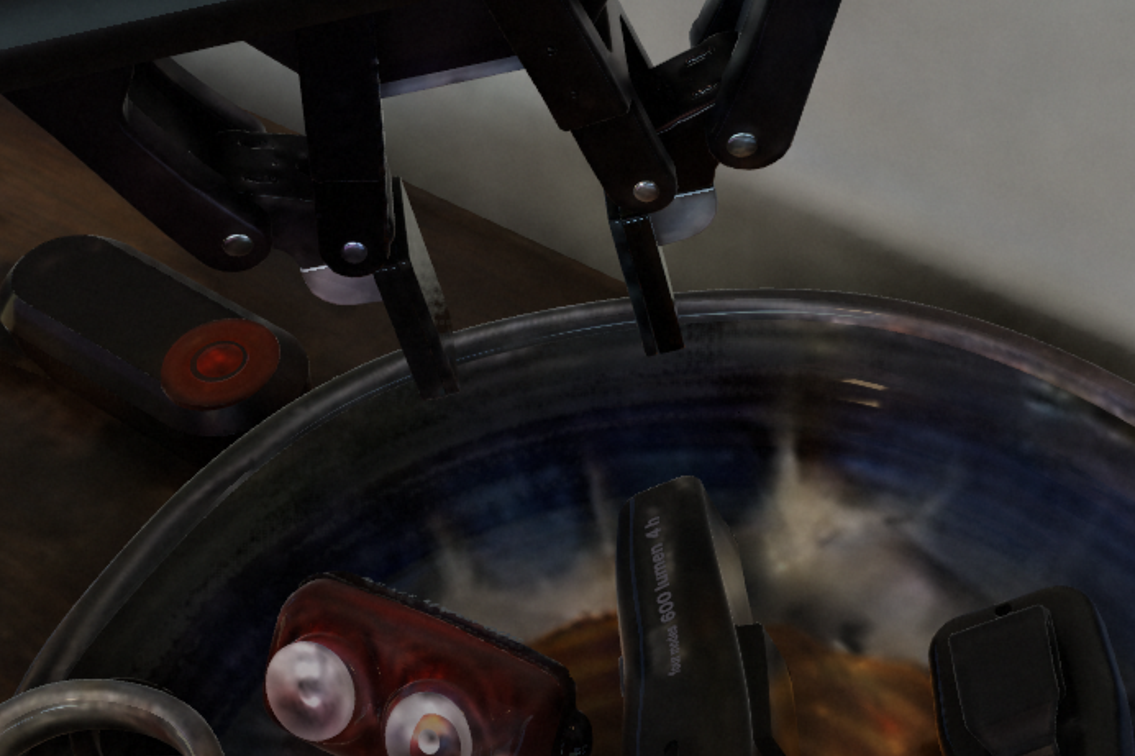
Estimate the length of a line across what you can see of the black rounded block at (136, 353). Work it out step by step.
Physical size ≈ 4.0 cm
Opposite edges: (106, 413), (178, 272)
Apparent size = √((178 − 106)² + (413 − 272)²) = 158 px
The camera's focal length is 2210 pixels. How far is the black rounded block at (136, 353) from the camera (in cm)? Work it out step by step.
Distance from the camera = focal length × physical size / apparent size = 2210 × 4.0 / 158 = 55.9 cm
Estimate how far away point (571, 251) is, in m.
0.578
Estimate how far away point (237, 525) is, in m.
0.480
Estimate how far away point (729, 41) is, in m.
0.364
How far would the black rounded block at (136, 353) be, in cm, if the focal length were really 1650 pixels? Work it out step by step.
Distance from the camera = focal length × physical size / apparent size = 1650 × 4.0 / 158 = 41.8 cm
